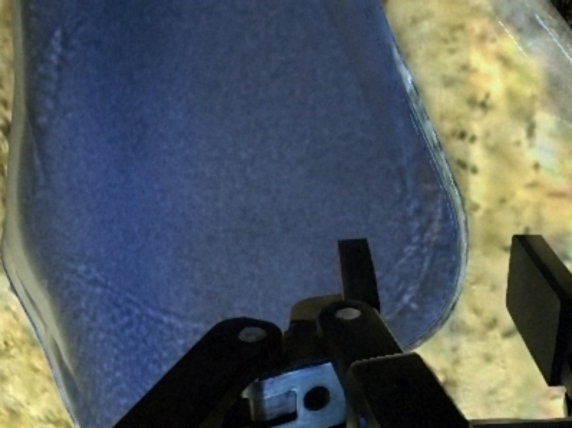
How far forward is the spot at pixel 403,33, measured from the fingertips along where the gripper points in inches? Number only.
1.7
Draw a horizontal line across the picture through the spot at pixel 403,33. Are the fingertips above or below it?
below
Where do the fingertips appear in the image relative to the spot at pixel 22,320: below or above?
above
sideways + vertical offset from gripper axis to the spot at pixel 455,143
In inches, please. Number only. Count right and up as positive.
+0.4, +1.0
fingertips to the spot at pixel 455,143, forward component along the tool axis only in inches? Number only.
1.3
